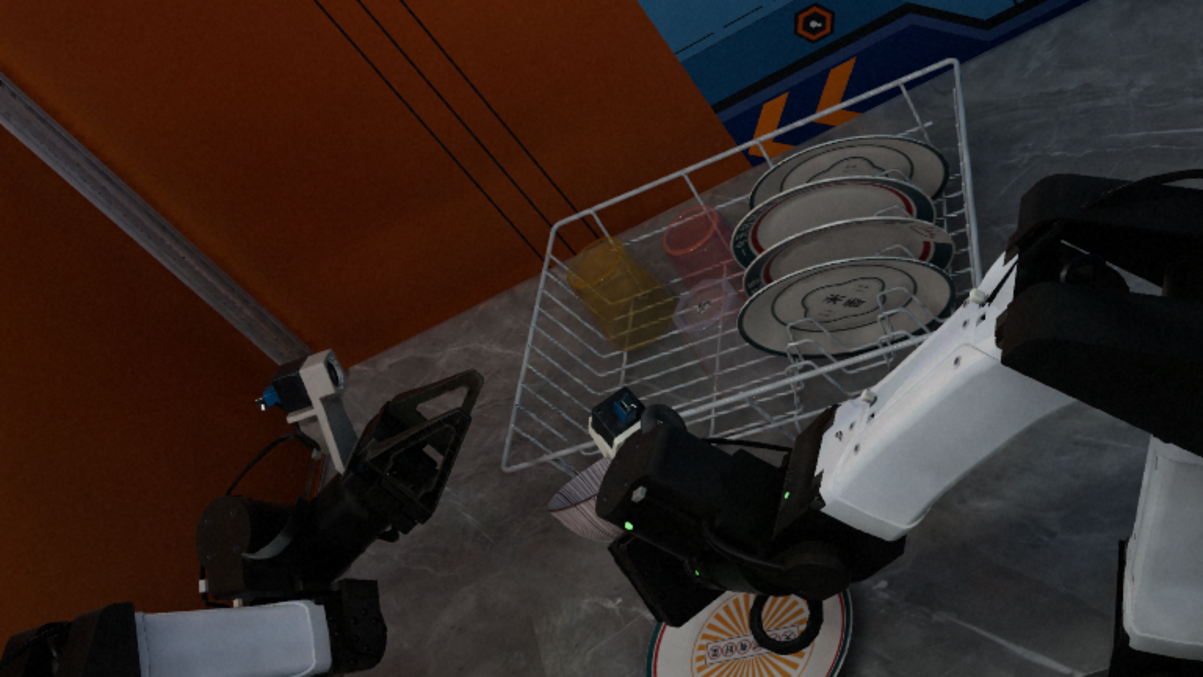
Of the white dish rack at (976,284) and the yellow cup at (600,286), the one nearer the lens is the white dish rack.
A grasp on the yellow cup at (600,286) requires a jaw opening of about 7.7 cm.
Along its longest axis, the yellow cup at (600,286) measures 11.6 cm.
The real-world distance between the yellow cup at (600,286) and the white dish rack at (976,284) is approximately 39.9 cm.
